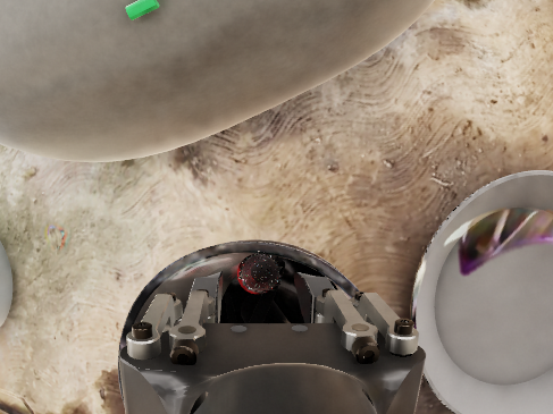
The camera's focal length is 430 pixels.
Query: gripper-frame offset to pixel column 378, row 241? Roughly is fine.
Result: right by 0.12 m, down by 0.02 m, forward by 0.15 m
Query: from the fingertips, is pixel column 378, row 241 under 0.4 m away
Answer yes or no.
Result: yes
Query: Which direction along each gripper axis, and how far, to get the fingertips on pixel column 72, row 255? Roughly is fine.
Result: left by 0.20 m, down by 0.05 m, forward by 0.23 m
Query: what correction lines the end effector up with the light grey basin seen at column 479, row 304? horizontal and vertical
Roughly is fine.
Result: right by 0.22 m, down by 0.08 m
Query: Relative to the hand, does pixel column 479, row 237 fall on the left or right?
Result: right
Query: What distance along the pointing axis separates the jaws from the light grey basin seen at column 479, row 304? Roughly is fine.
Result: 0.11 m
